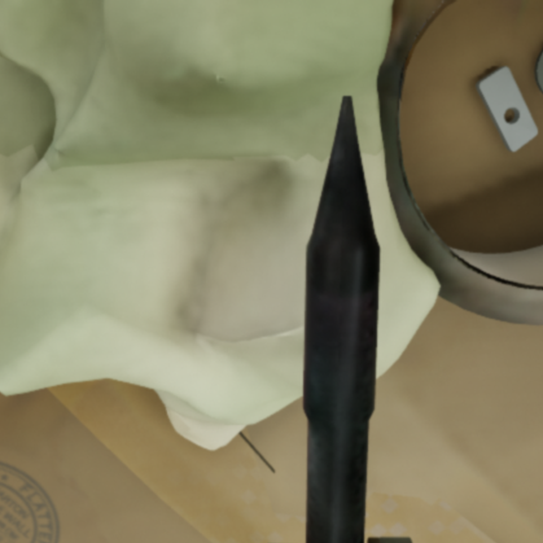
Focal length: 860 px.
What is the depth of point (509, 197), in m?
0.262
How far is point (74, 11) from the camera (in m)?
0.188
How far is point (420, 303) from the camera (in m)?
0.207
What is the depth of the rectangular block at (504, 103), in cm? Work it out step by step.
Real size ≈ 2.3 cm
Endpoints: (489, 72), (525, 143)
Size in the image = sqrt((525 - 489)^2 + (143 - 72)^2) = 80 px
Distance = focal length * real size / size in the image = 860 * 2.3 / 80 = 24.7 cm
